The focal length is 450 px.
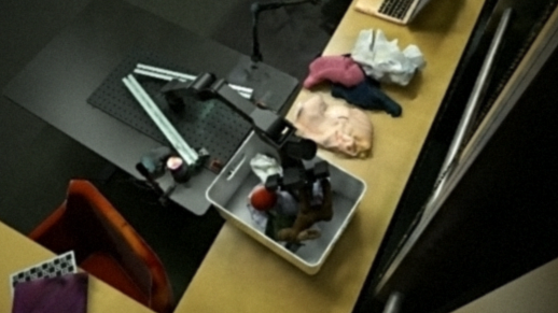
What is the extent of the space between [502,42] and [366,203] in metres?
0.66

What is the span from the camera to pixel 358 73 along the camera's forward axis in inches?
61.05

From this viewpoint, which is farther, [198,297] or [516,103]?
[198,297]

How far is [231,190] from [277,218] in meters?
0.20

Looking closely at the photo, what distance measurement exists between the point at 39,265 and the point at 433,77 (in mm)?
1458

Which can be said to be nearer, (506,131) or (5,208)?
(506,131)

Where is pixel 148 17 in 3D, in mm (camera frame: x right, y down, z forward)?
(-536, -569, 1837)

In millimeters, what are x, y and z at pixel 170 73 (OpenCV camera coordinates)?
(-393, -301, 1630)

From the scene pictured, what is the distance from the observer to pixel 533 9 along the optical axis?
146.6cm

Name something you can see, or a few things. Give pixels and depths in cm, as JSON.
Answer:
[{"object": "cup", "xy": [180, 174], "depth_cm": 143.9}, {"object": "peach cloth", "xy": [326, 128], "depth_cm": 151.1}, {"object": "brown plush moose", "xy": [301, 231], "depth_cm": 129.4}, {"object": "white cloth", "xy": [379, 61], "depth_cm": 152.8}, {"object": "chequered sheet", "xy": [41, 271], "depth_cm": 138.8}]

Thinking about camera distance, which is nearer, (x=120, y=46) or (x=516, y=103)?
(x=516, y=103)

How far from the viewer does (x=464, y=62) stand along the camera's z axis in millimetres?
2511

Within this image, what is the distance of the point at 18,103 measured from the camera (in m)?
1.69

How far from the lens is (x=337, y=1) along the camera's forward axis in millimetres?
2817

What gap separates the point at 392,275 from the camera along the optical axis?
1032 mm

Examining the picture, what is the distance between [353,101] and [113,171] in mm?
1401

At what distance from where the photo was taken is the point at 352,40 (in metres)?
1.72

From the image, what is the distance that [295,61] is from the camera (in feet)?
8.63
